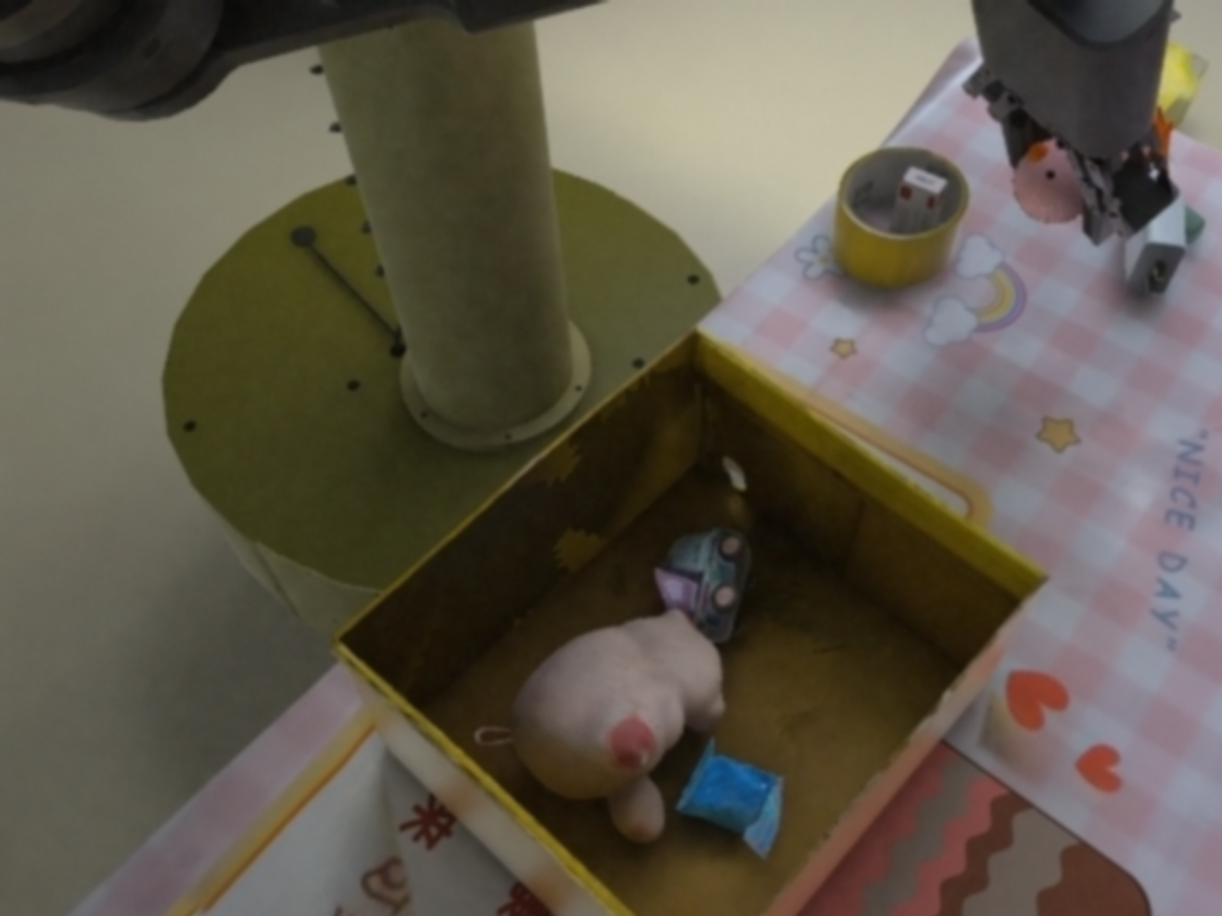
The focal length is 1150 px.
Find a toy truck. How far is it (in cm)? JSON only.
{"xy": [723, 574], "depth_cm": 59.2}
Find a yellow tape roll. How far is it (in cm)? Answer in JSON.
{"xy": [899, 257], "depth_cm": 72.9}
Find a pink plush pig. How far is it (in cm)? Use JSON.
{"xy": [571, 732], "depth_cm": 51.4}
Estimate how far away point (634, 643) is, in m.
0.55
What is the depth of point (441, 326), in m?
1.00
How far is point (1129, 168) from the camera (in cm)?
57.5
